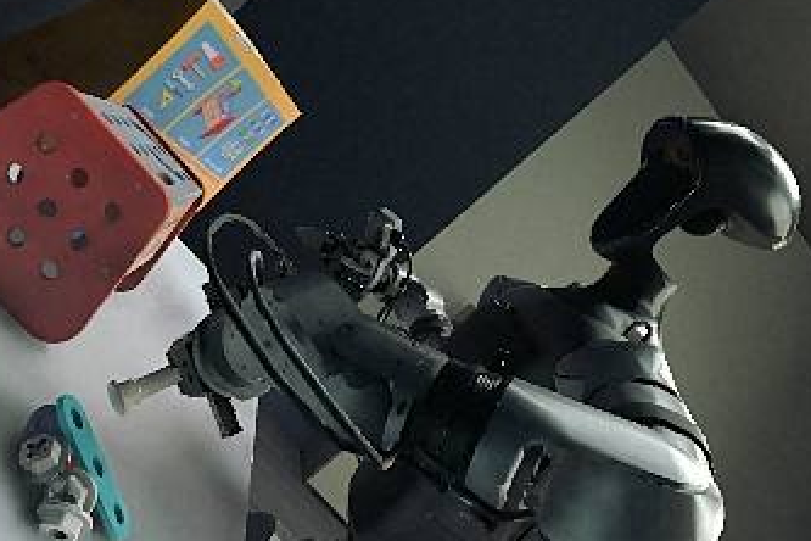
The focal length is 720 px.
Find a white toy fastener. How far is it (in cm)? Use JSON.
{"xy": [130, 398], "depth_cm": 52.7}
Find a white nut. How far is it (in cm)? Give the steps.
Location: (64, 517)
Edge pixels: (41, 521), (92, 521)
Size in the image = 92 - 41 = 51 px
Actual size ~ 2.8 cm
Depth = focal length * actual size / size in the image = 720 * 2.8 / 51 = 39.5 cm
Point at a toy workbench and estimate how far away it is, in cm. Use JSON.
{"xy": [105, 179], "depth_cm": 56.1}
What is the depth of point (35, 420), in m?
0.47
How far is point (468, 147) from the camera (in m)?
2.33
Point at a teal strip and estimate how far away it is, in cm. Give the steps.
Location: (81, 454)
Edge pixels: (61, 394), (125, 538)
Size in the image = sqrt((125 - 61)**2 + (538 - 394)**2) = 158 px
Actual size ~ 10.4 cm
Depth = focal length * actual size / size in the image = 720 * 10.4 / 158 = 47.4 cm
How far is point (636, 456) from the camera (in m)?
0.31
